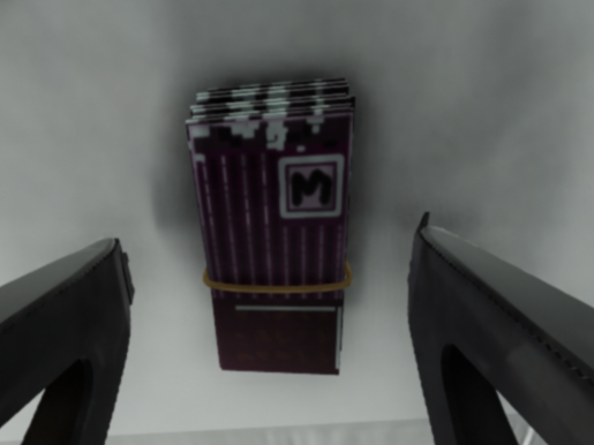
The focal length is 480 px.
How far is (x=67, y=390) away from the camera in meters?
0.065

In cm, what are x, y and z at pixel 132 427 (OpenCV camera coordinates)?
(-4.3, 5.3, 12.6)

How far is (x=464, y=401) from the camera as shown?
0.213ft

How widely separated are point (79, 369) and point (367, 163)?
55 mm

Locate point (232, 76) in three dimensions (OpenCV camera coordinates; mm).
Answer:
(-10, -23, 76)

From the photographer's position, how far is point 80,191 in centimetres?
8.7

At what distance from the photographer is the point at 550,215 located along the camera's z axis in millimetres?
90

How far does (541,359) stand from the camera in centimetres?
4.1

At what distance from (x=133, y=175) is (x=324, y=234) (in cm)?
3.7

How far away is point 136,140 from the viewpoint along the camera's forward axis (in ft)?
0.267

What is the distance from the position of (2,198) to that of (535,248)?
0.101 m

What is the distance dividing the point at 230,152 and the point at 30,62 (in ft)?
0.122

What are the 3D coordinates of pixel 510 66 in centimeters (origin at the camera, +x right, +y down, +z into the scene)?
(3.3, -2.4, 7.5)

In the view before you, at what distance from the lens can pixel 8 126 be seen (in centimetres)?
8.0

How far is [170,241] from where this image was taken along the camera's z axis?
93 millimetres

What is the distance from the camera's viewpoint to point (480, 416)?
0.210 ft

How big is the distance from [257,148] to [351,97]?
0.015 meters
